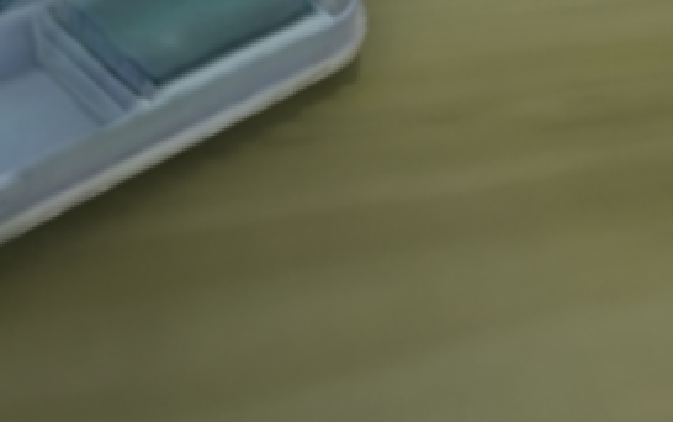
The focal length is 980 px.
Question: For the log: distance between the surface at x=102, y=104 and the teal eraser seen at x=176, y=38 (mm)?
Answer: 21

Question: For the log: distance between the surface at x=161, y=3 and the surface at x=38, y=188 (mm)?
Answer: 54

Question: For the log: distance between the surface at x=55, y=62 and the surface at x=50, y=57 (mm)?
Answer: 2

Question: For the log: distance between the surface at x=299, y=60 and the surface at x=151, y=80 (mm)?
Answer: 33

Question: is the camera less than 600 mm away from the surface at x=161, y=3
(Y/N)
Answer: Y.

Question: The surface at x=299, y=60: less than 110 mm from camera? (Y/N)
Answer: N.

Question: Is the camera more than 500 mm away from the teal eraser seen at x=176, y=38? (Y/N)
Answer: N.

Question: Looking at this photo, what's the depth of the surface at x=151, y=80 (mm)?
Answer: 208

